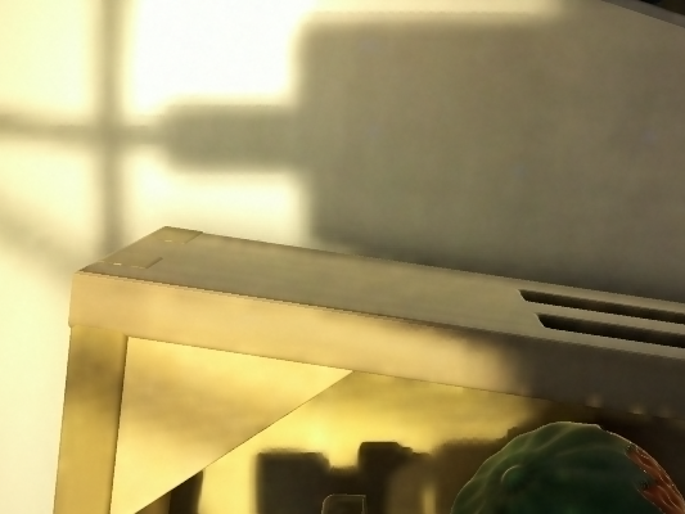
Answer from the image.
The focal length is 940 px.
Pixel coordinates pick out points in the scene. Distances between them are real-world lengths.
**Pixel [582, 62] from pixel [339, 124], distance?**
4.7 centimetres

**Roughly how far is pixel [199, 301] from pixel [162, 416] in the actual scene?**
1.8 centimetres

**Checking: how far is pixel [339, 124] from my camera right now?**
18.2 centimetres

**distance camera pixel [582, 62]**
17.8 centimetres

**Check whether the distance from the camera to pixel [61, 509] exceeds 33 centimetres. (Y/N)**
N

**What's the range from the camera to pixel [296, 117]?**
18.2 centimetres

